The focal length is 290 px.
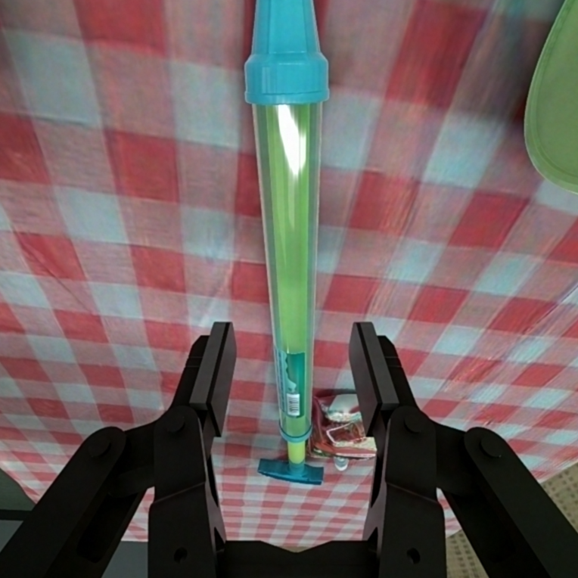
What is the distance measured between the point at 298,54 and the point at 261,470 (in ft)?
1.23

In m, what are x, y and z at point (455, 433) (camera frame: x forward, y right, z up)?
(0.085, 0.049, -0.042)

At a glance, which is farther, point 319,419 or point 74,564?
point 319,419

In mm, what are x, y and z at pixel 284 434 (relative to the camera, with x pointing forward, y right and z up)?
(257, -4, -128)

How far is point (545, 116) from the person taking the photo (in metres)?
0.10

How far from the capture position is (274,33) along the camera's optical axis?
94mm

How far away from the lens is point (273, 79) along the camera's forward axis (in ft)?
0.32

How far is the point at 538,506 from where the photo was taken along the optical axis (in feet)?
0.22

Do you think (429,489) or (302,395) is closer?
(429,489)

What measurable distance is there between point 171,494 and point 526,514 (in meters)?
0.08

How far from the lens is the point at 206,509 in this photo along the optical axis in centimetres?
6.3

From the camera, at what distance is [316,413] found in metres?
0.27

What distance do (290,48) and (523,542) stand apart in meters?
0.15

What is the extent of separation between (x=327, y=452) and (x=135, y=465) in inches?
9.46

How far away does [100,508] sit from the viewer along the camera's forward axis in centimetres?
8.3

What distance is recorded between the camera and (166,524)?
2.40 inches

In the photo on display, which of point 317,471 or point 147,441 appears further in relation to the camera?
point 317,471
